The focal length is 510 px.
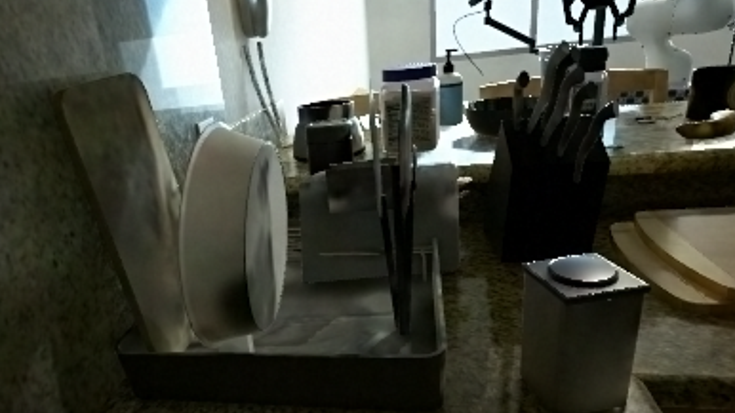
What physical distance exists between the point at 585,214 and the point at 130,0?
711 mm

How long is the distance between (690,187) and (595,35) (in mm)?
1128

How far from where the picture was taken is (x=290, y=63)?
5.397ft

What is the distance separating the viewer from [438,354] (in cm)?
49.8

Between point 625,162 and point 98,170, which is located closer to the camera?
point 98,170

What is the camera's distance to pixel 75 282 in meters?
0.512

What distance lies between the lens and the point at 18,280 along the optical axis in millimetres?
432

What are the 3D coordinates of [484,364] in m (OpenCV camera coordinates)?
(0.127, 0.186, 0.599)

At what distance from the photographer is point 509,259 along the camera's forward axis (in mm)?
846

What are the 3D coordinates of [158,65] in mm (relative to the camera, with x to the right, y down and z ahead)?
(-320, -208, 736)

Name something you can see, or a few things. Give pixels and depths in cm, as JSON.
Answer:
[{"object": "lidded canister", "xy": [562, 280], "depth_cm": 49.6}, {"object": "knife block", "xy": [537, 177], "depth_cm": 77.5}, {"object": "dish rack", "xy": [377, 229], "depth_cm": 78.2}, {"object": "rectangular container", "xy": [574, 358], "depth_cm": 49.4}, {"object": "round dish", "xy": [242, 288], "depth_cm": 45.5}, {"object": "banana", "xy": [722, 118], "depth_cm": 102.2}]

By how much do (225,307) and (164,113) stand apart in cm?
41.0

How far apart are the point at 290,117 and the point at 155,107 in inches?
35.71

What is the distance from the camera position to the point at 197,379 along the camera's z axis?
1.741ft

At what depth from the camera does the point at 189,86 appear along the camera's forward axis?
83.7cm

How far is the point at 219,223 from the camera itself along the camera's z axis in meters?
0.442
